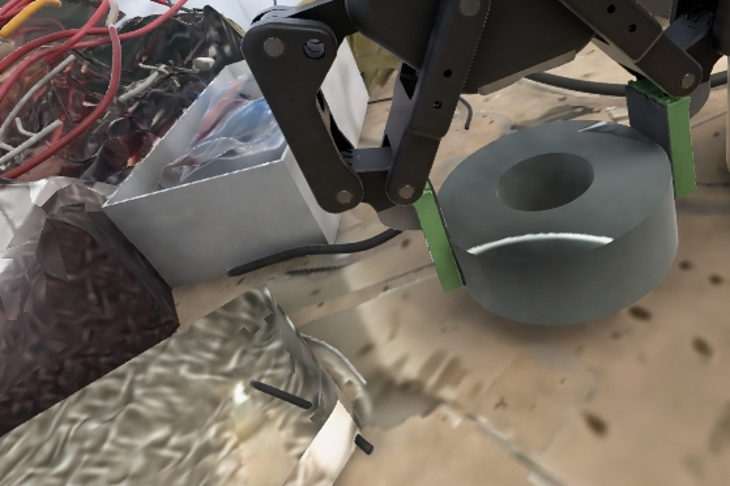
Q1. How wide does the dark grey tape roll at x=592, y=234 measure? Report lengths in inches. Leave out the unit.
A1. 2.7

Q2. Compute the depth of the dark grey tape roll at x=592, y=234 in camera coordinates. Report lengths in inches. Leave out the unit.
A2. 5.8

